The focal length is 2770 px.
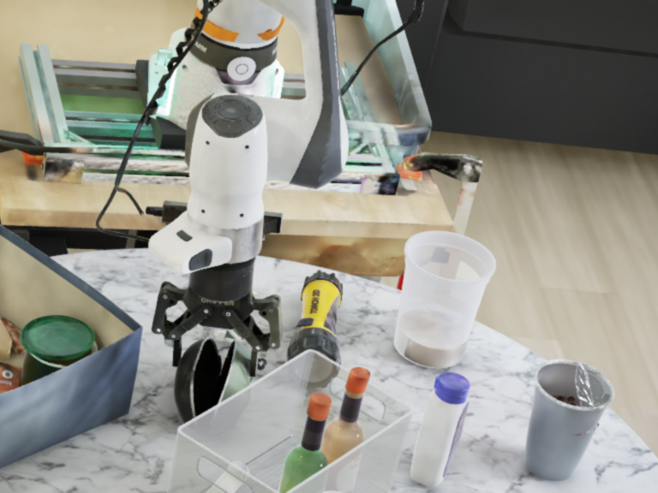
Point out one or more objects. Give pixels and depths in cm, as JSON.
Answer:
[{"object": "purple capped bottle", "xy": [433, 436], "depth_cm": 320.7}, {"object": "grey tumbler", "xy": [546, 457], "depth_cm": 328.2}, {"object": "translucent plastic tub", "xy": [425, 314], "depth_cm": 341.9}]

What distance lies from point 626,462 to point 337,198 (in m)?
0.55

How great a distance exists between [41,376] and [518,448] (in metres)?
0.59

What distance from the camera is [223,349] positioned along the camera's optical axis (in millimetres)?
3408

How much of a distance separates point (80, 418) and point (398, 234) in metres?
0.63

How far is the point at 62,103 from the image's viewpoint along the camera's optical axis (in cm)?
370.7

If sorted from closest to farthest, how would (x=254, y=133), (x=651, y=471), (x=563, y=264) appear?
1. (x=254, y=133)
2. (x=651, y=471)
3. (x=563, y=264)

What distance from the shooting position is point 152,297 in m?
3.48

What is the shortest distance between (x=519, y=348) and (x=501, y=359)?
0.04 meters

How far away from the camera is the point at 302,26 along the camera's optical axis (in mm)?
3134

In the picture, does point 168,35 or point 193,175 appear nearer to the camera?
point 193,175

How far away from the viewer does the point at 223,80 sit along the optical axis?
3.56 metres

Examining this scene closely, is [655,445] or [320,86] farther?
[655,445]

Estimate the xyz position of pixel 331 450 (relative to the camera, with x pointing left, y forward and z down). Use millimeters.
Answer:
(-3, 3118, 230)

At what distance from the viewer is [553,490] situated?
3.29 metres

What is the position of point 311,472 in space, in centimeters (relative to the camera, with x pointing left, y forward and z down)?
(1.9, 305.5, 24.9)

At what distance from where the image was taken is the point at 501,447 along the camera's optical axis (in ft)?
10.98

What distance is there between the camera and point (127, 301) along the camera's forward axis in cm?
345.7
